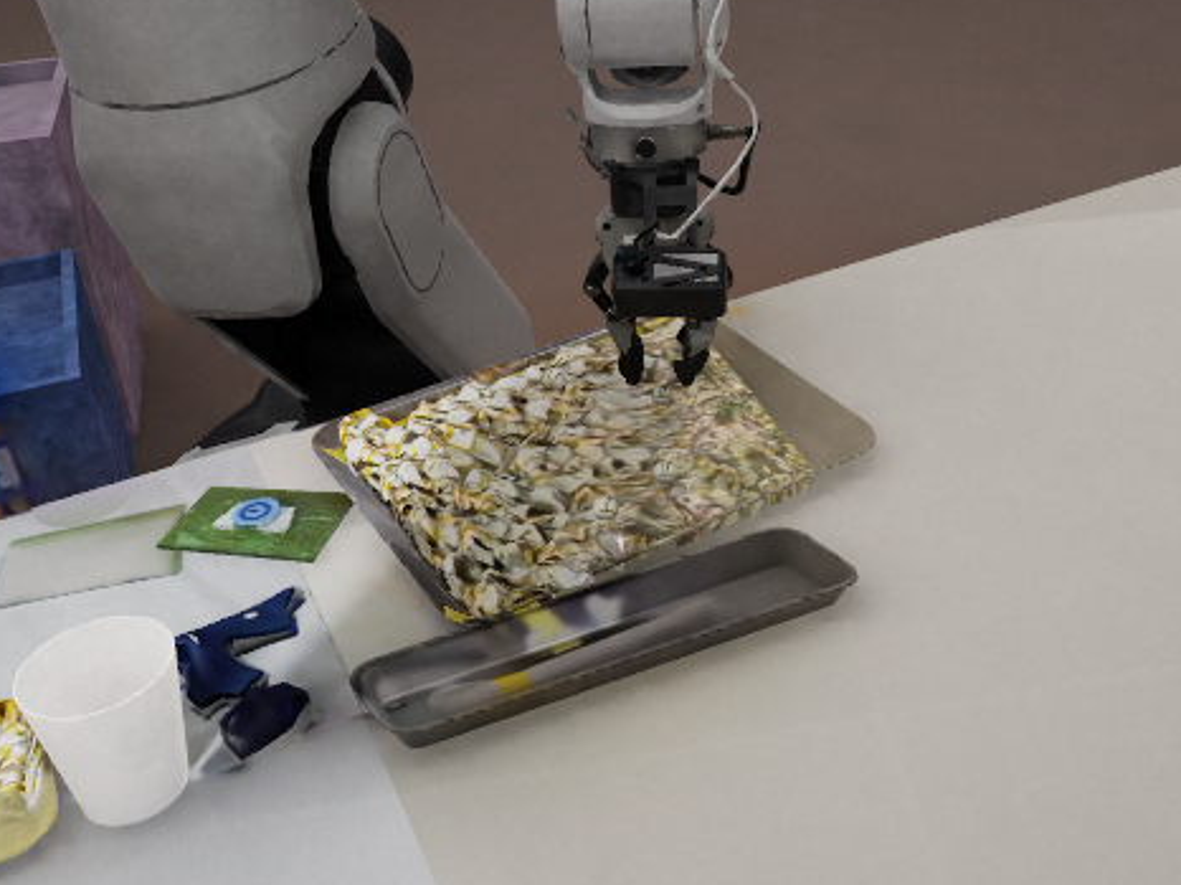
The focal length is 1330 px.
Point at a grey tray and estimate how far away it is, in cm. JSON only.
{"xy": [462, 678], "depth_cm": 71.5}
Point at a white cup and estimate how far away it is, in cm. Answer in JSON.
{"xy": [122, 713], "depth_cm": 59.9}
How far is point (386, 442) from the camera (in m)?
0.884
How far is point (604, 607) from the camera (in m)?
0.750
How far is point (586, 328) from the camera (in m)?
2.534
